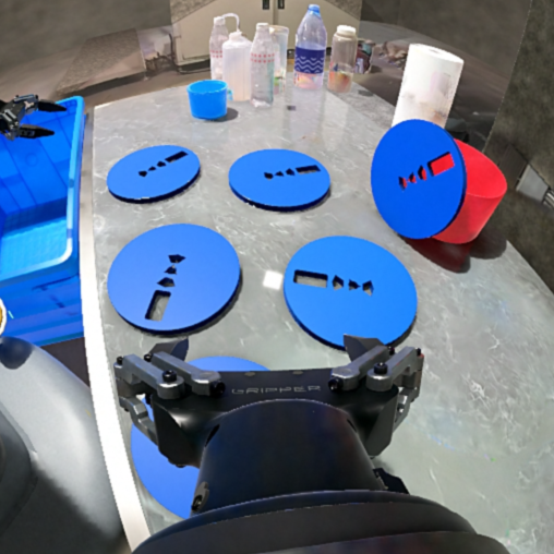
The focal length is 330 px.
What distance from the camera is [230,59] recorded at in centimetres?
69.6

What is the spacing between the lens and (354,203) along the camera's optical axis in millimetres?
543

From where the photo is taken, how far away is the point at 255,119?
28.49 inches

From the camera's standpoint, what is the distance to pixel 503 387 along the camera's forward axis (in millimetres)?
347

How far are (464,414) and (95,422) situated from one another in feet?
1.75

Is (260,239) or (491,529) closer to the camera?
(491,529)

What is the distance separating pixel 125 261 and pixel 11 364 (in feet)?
1.15

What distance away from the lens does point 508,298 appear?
43.7cm

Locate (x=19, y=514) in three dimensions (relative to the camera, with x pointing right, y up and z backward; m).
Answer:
(-0.386, -0.376, -0.311)

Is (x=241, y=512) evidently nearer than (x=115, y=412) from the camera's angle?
Yes

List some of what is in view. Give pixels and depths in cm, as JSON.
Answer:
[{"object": "white capped bottle", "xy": [344, 56], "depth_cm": 78.0}, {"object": "blue cup", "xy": [205, 94], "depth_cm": 65.6}, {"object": "white paper roll", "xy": [425, 84], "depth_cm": 57.0}]

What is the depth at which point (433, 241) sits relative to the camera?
1.640ft

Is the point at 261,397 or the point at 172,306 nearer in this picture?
the point at 261,397

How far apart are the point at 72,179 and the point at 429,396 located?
28.54 inches

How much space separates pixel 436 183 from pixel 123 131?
676mm

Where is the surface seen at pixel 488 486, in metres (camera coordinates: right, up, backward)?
(0.240, -0.234, -0.271)

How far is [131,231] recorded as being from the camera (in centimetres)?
47.3

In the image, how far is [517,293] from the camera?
44.3 cm
